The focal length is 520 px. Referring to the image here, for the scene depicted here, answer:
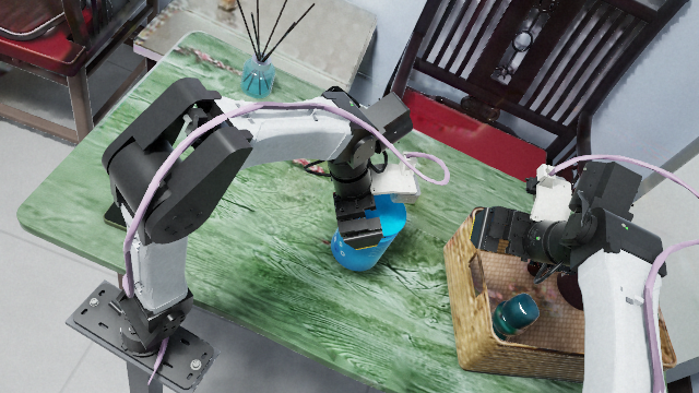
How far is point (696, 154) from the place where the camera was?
4.458 ft

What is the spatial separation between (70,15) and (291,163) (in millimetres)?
771

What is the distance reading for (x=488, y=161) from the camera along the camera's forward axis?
1.644 m

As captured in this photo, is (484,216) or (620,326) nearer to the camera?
(620,326)

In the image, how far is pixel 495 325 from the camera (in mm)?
870

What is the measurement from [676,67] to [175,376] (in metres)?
1.656

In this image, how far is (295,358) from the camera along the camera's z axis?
1.590 m

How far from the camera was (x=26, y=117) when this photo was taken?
1.697 meters

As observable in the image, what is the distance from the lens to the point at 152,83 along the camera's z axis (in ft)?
3.472

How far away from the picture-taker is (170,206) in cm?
43.6

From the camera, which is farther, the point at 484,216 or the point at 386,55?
the point at 386,55

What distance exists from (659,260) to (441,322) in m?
0.490

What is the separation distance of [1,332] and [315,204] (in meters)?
1.017

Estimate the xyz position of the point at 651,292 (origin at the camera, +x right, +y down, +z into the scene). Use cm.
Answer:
(27.3, 8.6, 46.6)

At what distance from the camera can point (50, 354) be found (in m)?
1.399

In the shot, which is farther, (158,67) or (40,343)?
(40,343)

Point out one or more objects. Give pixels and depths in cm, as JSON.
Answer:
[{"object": "armchair", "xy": [499, 96], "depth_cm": 168.8}, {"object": "teal bottle", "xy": [250, 82], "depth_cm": 108.4}, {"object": "red chair seat", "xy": [62, 55], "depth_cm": 135.3}]

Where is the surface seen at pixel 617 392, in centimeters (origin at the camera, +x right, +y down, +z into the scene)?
(21.3, 15.6, 40.9)
